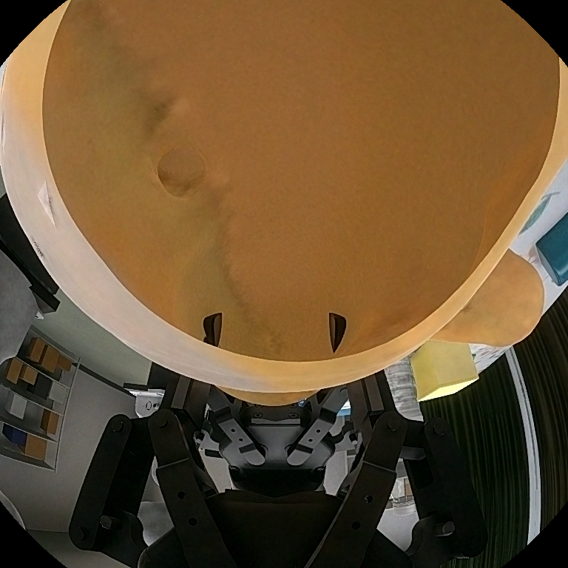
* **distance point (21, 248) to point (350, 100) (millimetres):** 342
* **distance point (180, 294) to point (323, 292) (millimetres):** 87
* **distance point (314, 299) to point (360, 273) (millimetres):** 53
